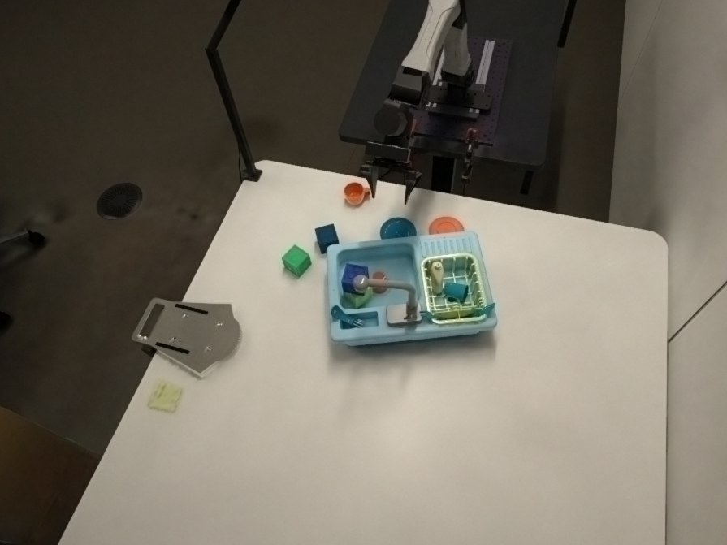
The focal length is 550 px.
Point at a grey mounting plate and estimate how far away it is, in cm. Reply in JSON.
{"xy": [190, 336], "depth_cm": 139.6}
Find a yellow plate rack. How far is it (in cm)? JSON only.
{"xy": [455, 317], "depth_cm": 131.9}
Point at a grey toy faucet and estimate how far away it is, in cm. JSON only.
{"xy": [395, 317], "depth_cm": 127.3}
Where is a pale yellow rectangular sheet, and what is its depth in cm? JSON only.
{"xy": [161, 392], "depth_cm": 134.0}
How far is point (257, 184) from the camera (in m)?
1.681
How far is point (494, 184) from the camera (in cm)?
241.4
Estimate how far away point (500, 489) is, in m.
1.158
